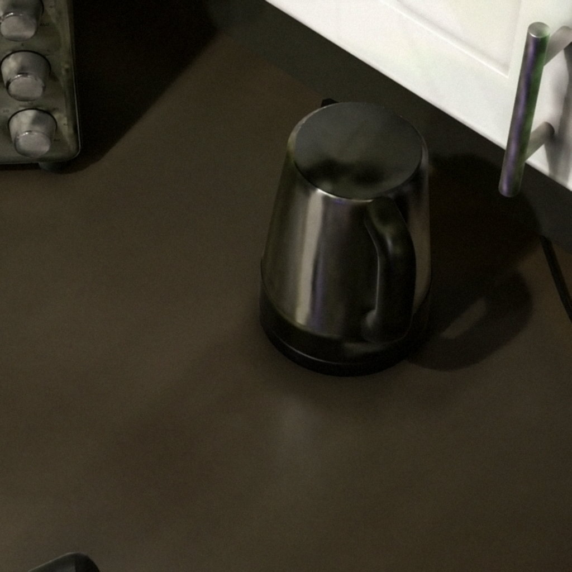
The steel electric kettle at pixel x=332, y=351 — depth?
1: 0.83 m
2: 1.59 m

2: 1.59 m

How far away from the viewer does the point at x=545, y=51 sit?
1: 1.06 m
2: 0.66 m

1: 1.06 m

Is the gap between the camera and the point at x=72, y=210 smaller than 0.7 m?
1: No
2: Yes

1: No

